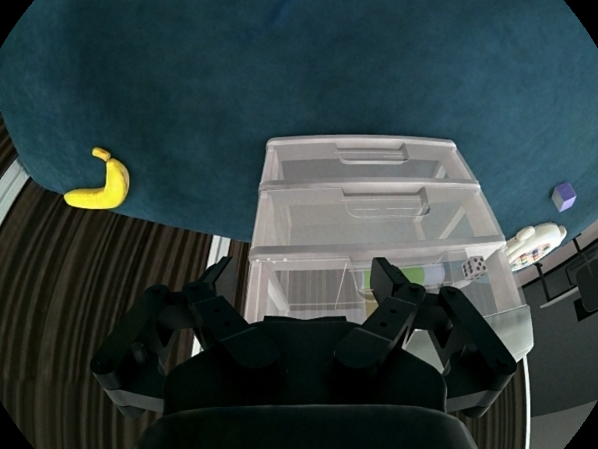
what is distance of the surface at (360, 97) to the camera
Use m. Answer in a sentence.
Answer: The surface at (360, 97) is at a depth of 0.190 m.
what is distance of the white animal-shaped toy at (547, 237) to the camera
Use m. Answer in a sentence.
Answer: The white animal-shaped toy at (547, 237) is at a depth of 0.329 m.
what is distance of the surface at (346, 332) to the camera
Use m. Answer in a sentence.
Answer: The surface at (346, 332) is at a depth of 0.075 m.
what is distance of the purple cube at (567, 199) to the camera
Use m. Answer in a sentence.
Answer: The purple cube at (567, 199) is at a depth of 0.225 m.
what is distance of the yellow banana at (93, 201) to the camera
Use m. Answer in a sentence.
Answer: The yellow banana at (93, 201) is at a depth of 0.264 m.
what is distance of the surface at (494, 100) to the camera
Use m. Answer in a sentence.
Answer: The surface at (494, 100) is at a depth of 0.166 m.
